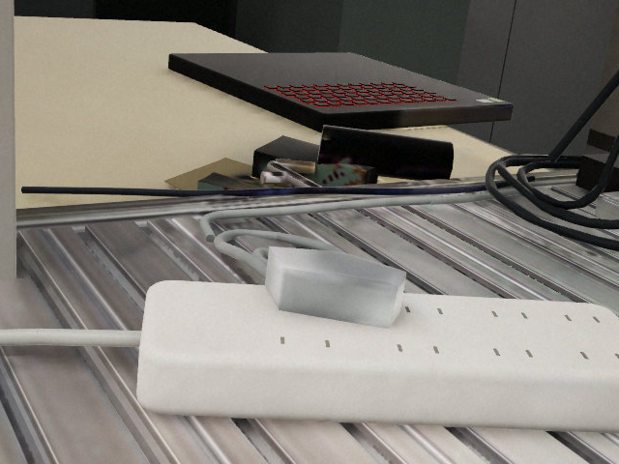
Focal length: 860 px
[request] Could you check which is nearer to the camera, the surface at <41, 171> or the white power strip located at <393, 357>?
[reply] The white power strip located at <393, 357>.
[request] Could you work out the distance between the black laptop located at <407, 102> and the white power strip located at <393, 357>? [centimeters] Roughly is fine.
[reply] 73 centimetres.
[request] Which is closer: the black laptop located at <407, 102>, the surface at <290, 57>?
[reply] The black laptop located at <407, 102>.
